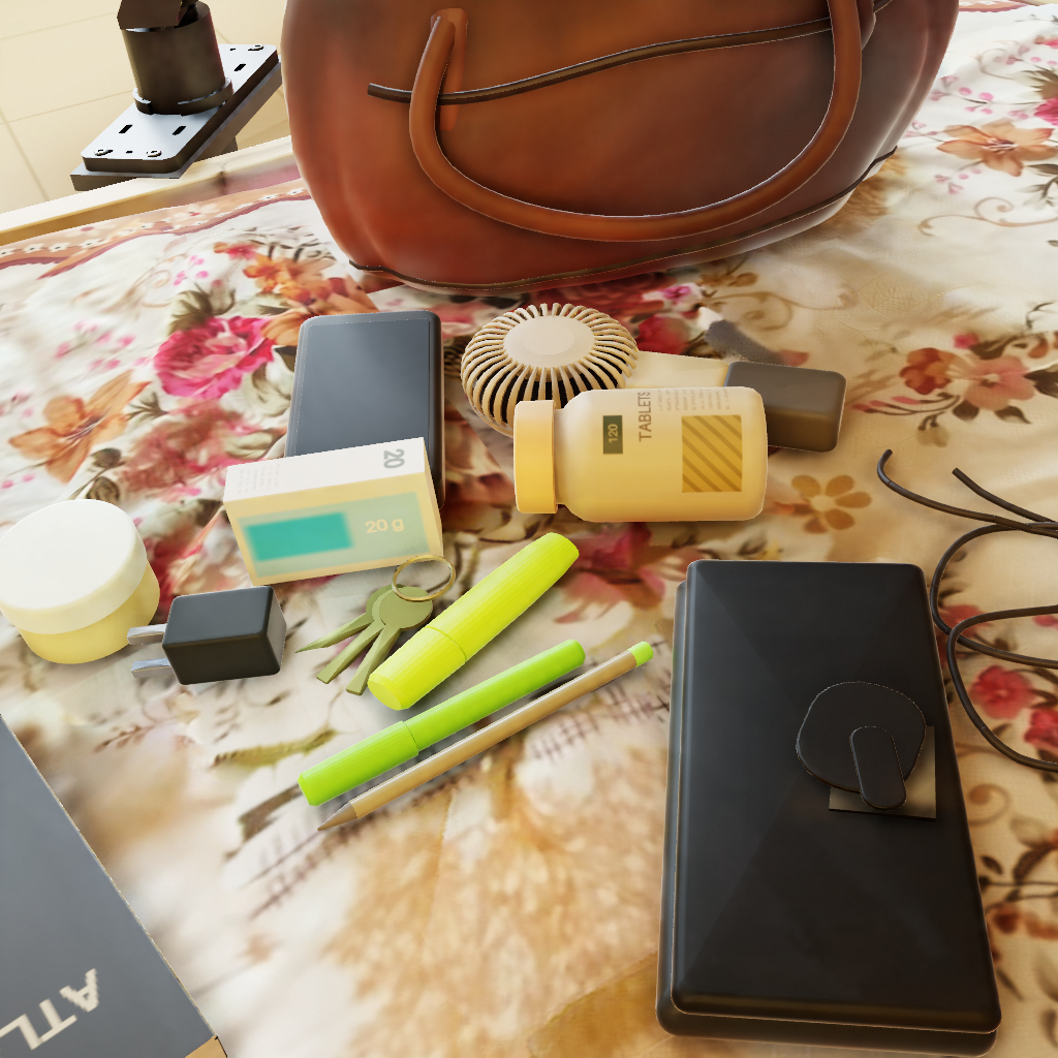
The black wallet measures 9.4 cm across.
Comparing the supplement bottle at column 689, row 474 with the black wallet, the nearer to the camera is the black wallet.
